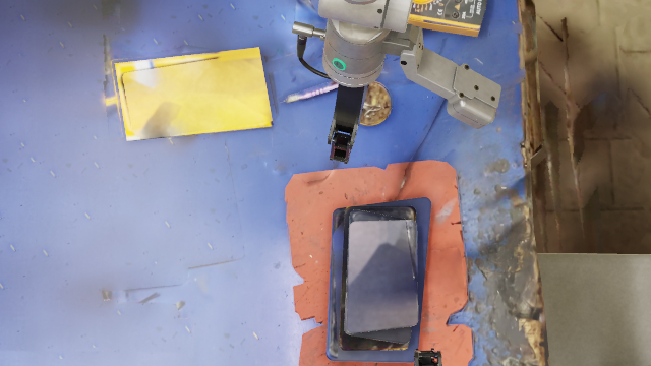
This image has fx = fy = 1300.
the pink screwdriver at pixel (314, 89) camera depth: 5 ft.
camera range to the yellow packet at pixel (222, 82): 5 ft.
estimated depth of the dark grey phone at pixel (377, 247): 5 ft.
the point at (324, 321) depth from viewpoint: 5 ft.
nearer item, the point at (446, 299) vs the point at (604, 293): The point at (446, 299).
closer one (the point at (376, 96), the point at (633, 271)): The point at (376, 96).
